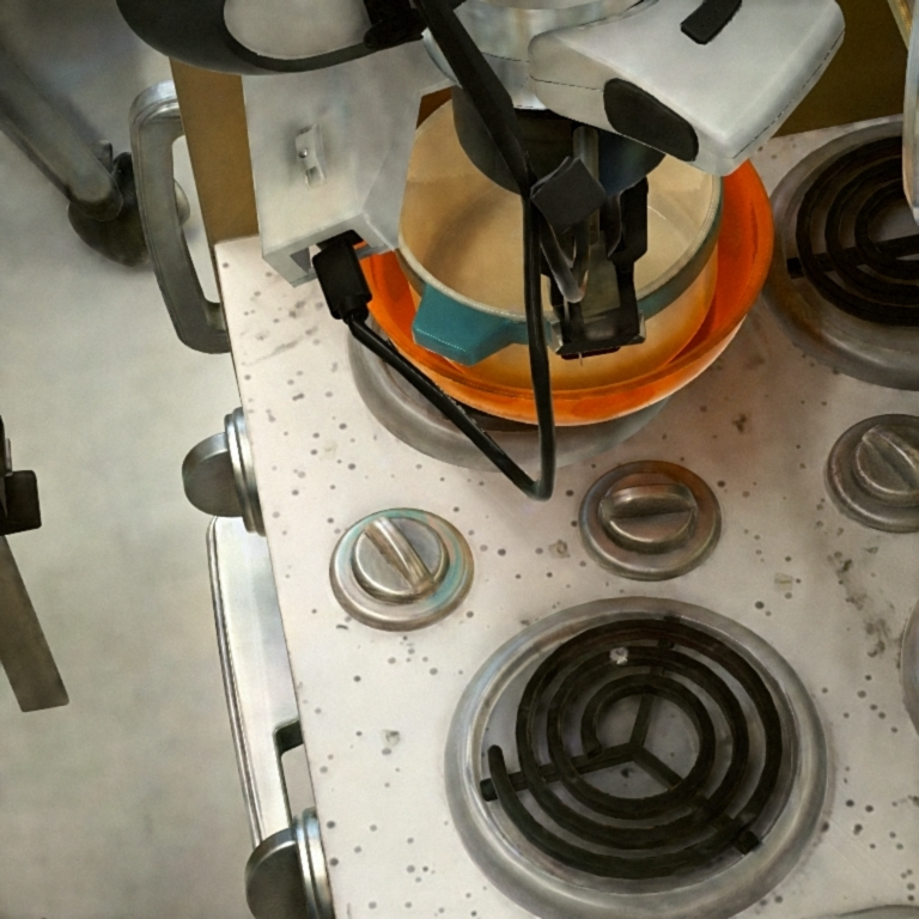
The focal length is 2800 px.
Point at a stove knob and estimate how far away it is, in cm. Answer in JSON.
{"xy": [391, 547], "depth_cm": 102.7}
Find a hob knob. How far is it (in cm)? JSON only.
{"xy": [647, 517], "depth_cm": 103.8}
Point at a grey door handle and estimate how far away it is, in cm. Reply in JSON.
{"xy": [176, 281], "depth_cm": 122.9}
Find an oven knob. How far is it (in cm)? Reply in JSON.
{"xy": [275, 895], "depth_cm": 102.3}
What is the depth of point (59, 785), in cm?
166.1
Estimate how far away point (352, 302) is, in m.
0.813
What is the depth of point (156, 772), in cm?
166.1
